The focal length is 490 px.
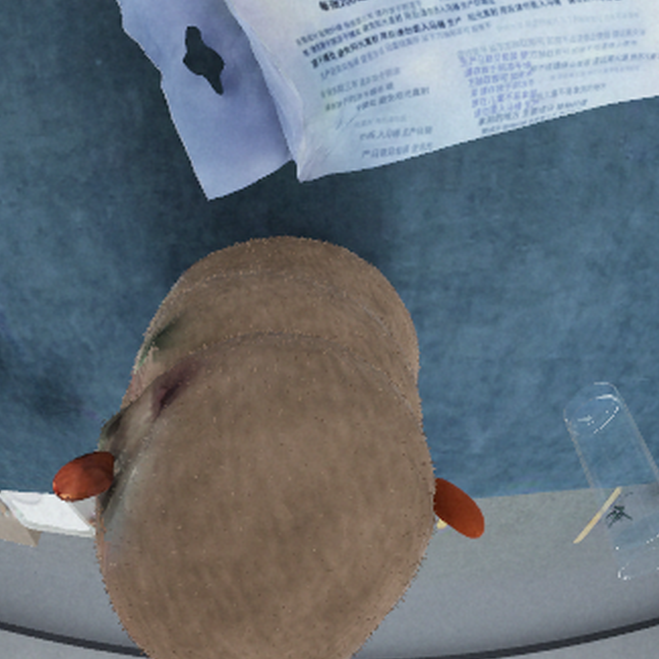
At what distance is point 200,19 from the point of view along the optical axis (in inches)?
6.13

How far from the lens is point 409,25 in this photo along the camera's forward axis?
120 mm

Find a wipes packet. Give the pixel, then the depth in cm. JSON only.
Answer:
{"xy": [371, 35], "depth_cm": 12.2}

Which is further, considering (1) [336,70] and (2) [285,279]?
(2) [285,279]

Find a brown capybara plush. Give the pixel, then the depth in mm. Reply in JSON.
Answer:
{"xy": [228, 562], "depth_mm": 79}

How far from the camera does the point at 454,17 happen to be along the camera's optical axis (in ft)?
0.389

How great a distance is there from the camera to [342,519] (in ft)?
0.280

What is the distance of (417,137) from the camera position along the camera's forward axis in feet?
0.504

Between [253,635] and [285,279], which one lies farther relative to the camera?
[285,279]

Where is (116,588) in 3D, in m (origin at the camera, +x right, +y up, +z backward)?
(-0.047, -0.058, -0.091)

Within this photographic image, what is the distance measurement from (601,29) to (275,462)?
0.513ft

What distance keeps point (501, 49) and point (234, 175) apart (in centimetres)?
11.5

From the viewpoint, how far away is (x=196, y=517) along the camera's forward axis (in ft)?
0.272

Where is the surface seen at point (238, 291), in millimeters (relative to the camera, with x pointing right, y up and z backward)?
(-30, 13, -162)

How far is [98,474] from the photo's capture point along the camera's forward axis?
105mm

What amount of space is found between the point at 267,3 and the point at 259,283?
0.094m

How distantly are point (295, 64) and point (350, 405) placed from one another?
10.5cm

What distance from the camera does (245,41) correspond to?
16.6cm

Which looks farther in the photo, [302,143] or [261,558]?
[302,143]
